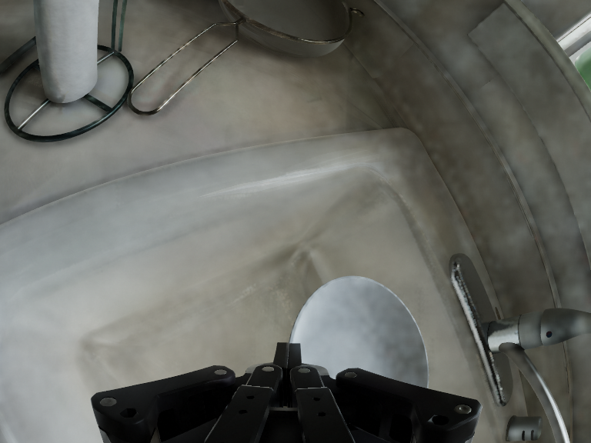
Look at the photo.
Q: How far does the air gap cap at (515, 428) lie from the point of view of this shot, in cm? No need to be exact. Reply in plain English.
A: The picture puts the air gap cap at (515, 428) at a depth of 24 centimeters.
Q: How far does the faucet at (551, 334) lie from the point of view of this shot, in cm? No need to be exact. Reply in plain English.
A: The picture puts the faucet at (551, 334) at a depth of 19 centimeters.
Q: How far does point (511, 322) lie from the point of view of this shot, in cm? No need to be exact. Reply in plain English.
A: The picture puts point (511, 322) at a depth of 25 centimeters.
Q: How far does the tap spout at (509, 348) lie from the point of view of this shot, in cm? No need to be exact. Reply in plain English.
A: The picture puts the tap spout at (509, 348) at a depth of 23 centimeters.
Q: How far does the round kitchen utensil at (284, 28) lie from the point of view of this shot, in cm? No need to be exact. Reply in plain English.
A: The picture puts the round kitchen utensil at (284, 28) at a depth of 33 centimeters.
